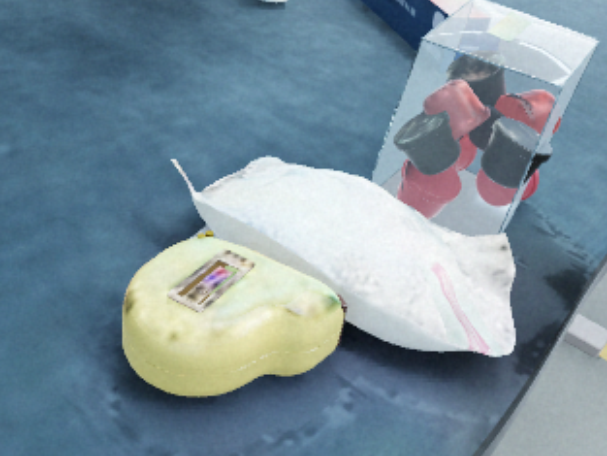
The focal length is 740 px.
- From this vantage point, how far off is the white packet @ (359, 245)? Measure in inches. Leave out the unit.
= 13.6
- Depth estimate for the point at (543, 264), please. Measure in inches. Leave out the unit.
= 16.1
- Am I right that the point at (377, 412) is closer to the camera than the clear plastic box @ (437, 152), or not? Yes or no?
= Yes
- So how far away from us is the point at (495, 375) in this picture? Measure in inches. Leave out the unit.
= 13.2
- What depth does the camera see the point at (534, 229) at? Measure in inches. Leave out the unit.
= 17.2
- Report the depth value at the point at (549, 181). Measure in inches. Leave out the unit.
= 19.1
